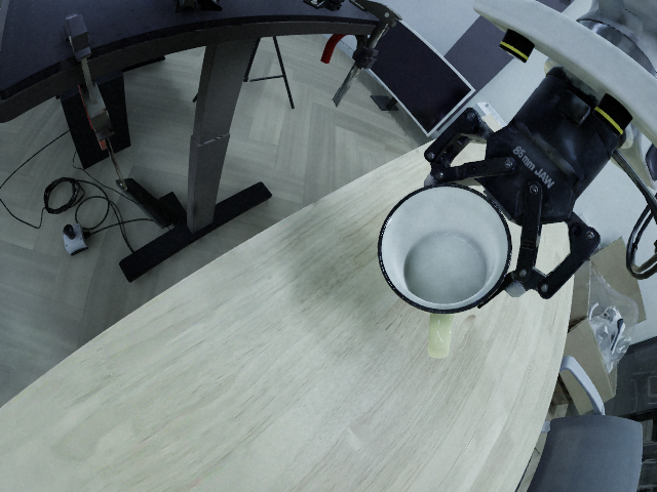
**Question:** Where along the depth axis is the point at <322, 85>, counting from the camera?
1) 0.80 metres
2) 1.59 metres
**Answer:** 2) 1.59 metres

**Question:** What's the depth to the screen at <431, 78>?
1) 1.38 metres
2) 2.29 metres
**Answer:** 1) 1.38 metres

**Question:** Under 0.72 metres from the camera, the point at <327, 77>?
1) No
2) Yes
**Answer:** 1) No

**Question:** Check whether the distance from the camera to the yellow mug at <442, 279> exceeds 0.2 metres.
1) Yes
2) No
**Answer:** 1) Yes

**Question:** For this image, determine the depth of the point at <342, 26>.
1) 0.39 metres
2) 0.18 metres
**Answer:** 1) 0.39 metres

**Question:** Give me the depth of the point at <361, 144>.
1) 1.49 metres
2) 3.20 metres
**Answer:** 1) 1.49 metres

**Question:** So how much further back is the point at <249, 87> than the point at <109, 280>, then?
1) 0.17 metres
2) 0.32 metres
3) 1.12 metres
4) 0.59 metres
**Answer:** 4) 0.59 metres

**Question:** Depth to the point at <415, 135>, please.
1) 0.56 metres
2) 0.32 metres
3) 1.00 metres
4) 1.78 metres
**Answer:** 4) 1.78 metres

